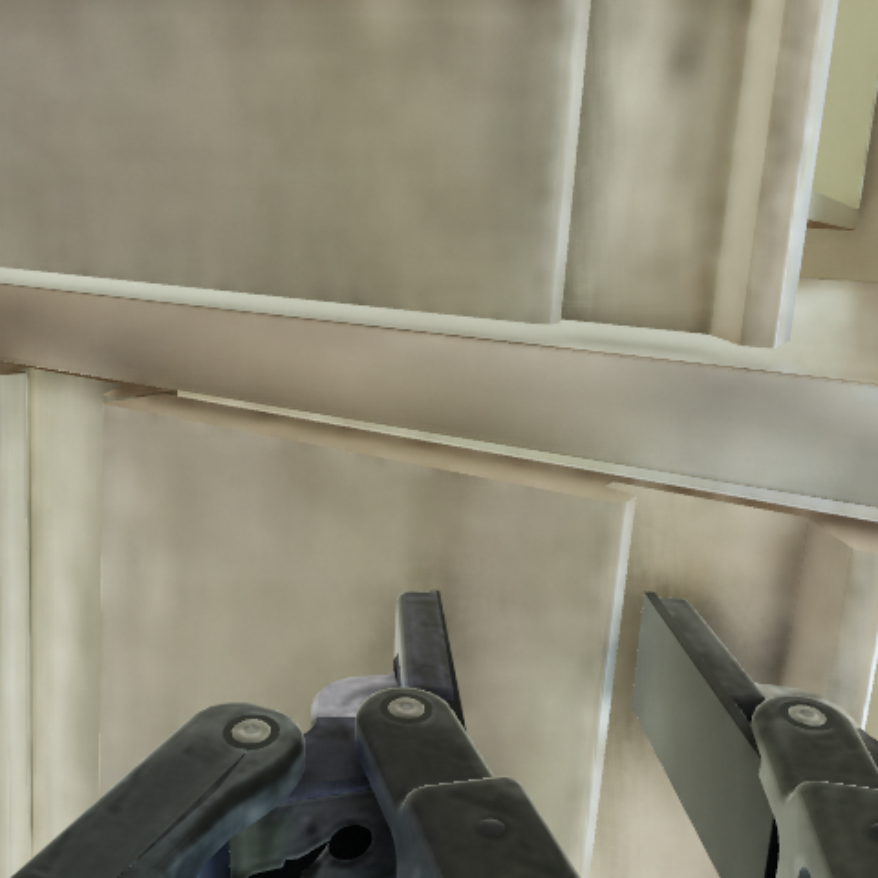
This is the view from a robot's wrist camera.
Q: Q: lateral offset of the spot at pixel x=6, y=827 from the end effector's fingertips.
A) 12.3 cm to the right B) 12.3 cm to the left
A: B
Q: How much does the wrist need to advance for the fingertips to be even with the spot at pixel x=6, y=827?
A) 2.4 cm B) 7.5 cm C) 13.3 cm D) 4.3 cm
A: B
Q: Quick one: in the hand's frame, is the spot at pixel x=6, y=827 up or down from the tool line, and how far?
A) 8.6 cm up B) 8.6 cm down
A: B
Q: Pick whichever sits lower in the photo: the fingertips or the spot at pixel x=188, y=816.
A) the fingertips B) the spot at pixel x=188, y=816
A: B
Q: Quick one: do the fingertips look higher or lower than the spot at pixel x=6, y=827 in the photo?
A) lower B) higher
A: B
